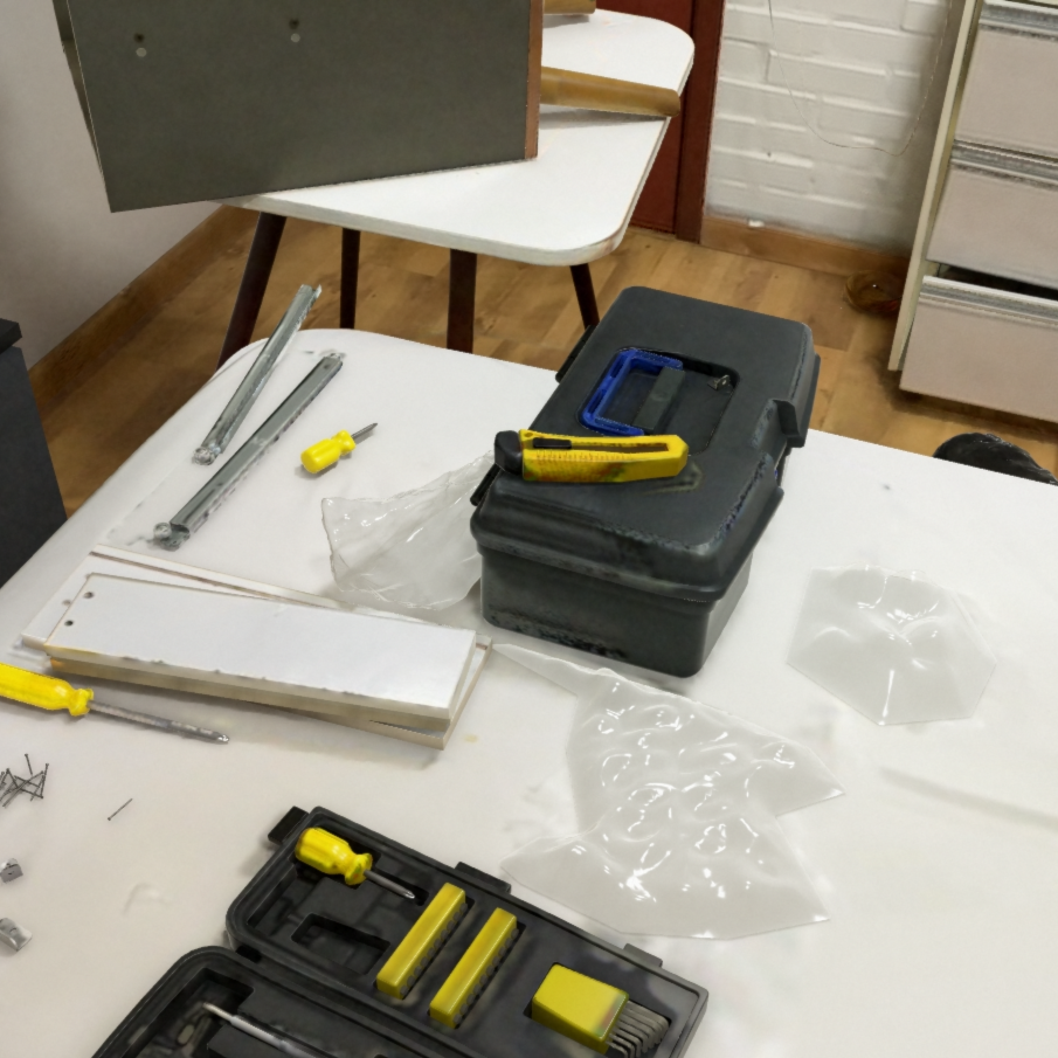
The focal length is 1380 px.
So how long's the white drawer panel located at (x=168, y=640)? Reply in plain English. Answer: It comes to about 30.4 centimetres.
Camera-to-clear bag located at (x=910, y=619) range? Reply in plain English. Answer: About 111.7 centimetres.
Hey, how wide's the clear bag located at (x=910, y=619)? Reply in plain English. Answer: Somewhere near 16.4 centimetres.
